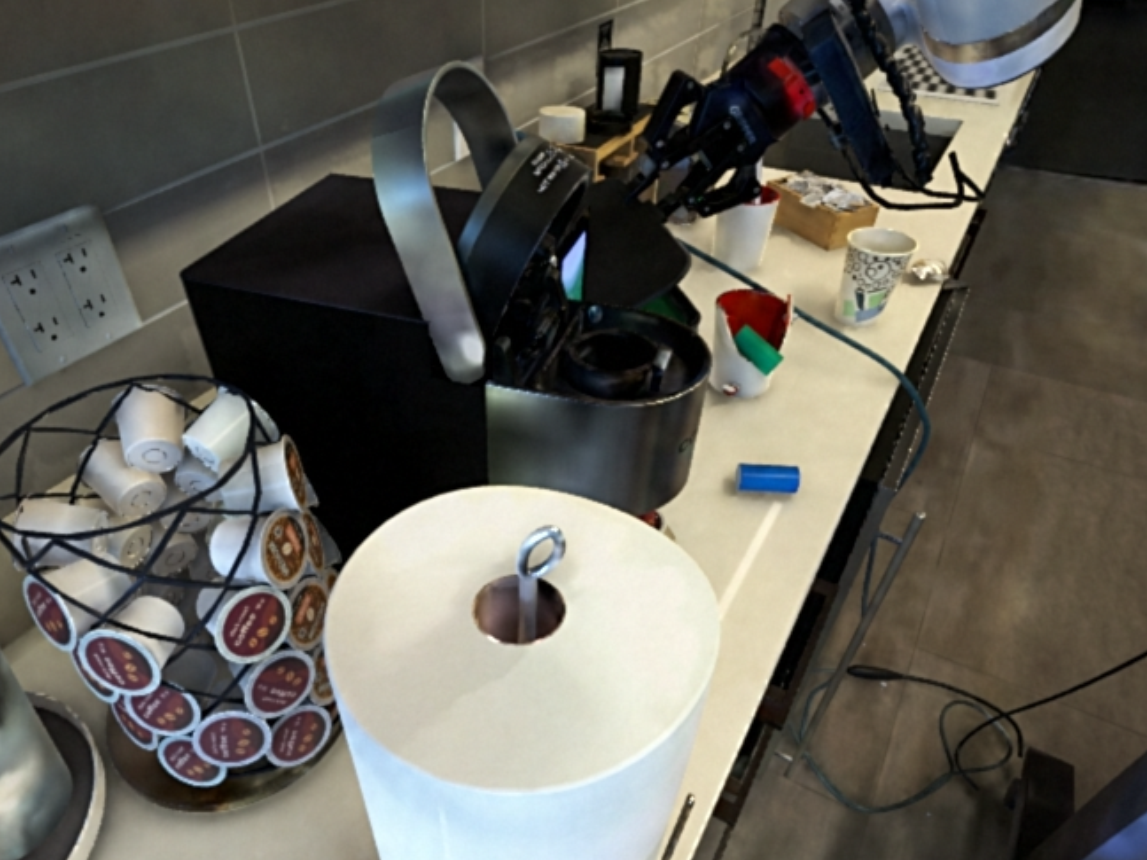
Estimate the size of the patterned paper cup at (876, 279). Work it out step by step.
True span ≈ 13.4 cm
Opposite edges: (868, 327), (885, 228)
Span in pixels = sqrt((885 - 868)^2 + (327 - 228)^2) = 100 px
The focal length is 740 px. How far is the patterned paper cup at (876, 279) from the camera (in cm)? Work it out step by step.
Depth = focal length * true span / span in pixels = 740 * 13.4 / 100 = 99.2 cm
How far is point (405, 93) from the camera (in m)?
0.391
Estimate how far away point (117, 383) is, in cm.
50.1
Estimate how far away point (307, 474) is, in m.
0.570
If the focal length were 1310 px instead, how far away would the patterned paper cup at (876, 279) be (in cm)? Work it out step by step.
Depth = focal length * true span / span in pixels = 1310 * 13.4 / 100 = 175.5 cm
